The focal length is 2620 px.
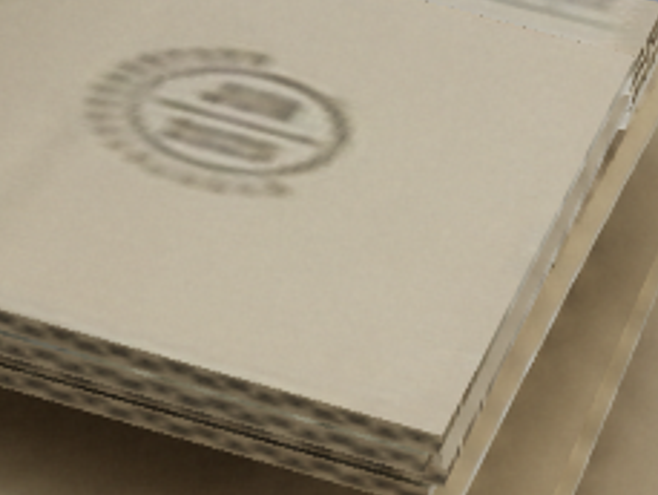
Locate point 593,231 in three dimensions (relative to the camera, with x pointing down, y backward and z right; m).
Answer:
(-0.002, -0.338, 0.034)

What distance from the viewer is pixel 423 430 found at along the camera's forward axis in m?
0.258

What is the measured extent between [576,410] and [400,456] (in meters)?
0.164

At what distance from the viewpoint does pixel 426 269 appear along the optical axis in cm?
28.5

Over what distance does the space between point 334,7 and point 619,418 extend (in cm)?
18.4

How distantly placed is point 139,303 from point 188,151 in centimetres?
3.4

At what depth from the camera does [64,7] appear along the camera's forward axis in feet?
1.076

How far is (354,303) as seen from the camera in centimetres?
27.7

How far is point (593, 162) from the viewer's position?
323mm

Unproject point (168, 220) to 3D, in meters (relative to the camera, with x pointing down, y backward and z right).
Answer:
(-0.003, -0.287, -0.017)

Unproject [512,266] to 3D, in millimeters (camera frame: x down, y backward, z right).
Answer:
(2, -288, 20)

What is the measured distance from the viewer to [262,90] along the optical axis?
1.037 feet

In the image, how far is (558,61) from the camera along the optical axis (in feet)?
1.096

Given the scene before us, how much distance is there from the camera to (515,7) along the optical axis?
347 millimetres

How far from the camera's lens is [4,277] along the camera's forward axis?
272mm
